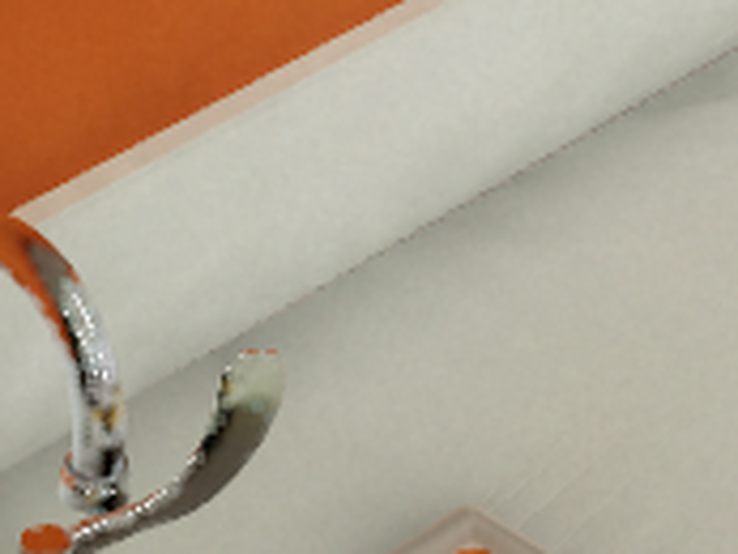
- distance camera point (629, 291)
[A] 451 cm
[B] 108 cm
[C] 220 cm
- C
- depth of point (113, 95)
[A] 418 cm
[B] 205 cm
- B
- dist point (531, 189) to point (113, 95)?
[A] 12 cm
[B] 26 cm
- B
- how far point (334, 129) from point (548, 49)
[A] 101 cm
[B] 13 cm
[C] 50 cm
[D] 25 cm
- B
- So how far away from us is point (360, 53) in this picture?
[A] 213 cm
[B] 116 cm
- A
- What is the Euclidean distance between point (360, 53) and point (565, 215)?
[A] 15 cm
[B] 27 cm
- A
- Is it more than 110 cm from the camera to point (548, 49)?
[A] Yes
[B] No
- A
